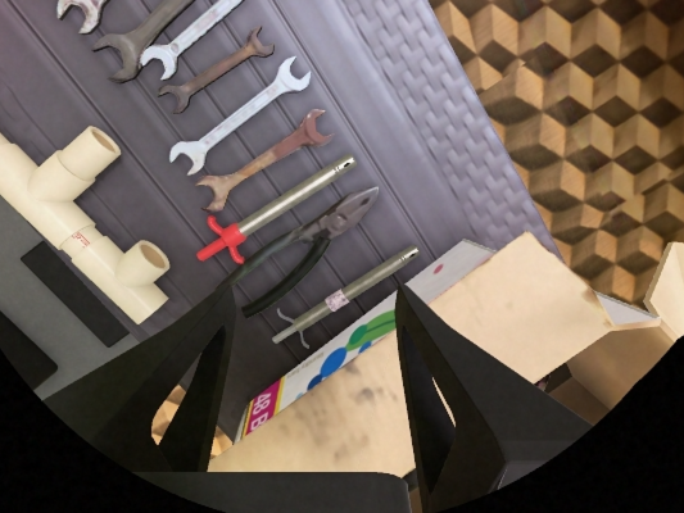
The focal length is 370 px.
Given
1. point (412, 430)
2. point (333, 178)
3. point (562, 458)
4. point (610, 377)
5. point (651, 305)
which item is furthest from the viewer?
point (333, 178)

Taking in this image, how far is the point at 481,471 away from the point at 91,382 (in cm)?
7.8

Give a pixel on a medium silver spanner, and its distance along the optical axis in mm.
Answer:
[234,123], 335 mm

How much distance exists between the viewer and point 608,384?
26.8cm

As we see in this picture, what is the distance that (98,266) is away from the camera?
32.5 centimetres

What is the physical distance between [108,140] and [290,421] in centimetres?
29.5

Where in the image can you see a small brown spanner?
(211,77)

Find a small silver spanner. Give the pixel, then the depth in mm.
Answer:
[162, 50], 315 mm

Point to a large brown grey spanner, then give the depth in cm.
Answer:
[127,41], 31.1 cm

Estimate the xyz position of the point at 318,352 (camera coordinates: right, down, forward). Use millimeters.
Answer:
(-26, 105, 400)

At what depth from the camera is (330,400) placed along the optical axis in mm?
220

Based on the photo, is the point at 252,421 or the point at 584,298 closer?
the point at 584,298

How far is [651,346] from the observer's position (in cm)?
19.1

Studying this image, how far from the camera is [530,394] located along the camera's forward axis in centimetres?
7.3

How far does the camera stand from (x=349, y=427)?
210 millimetres

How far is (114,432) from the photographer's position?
0.065m

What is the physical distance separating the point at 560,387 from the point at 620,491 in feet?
1.280

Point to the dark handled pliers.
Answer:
(365, 199)

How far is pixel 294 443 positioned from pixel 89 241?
26.0 centimetres

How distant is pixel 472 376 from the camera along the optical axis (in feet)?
0.256

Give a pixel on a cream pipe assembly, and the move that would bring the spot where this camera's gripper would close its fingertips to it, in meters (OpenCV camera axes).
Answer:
(26, 187), offset (-0.260, -0.074, 0.169)

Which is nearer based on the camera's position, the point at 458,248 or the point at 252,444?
the point at 252,444

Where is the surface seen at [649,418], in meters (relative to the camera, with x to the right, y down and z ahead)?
(0.011, 0.006, 0.014)
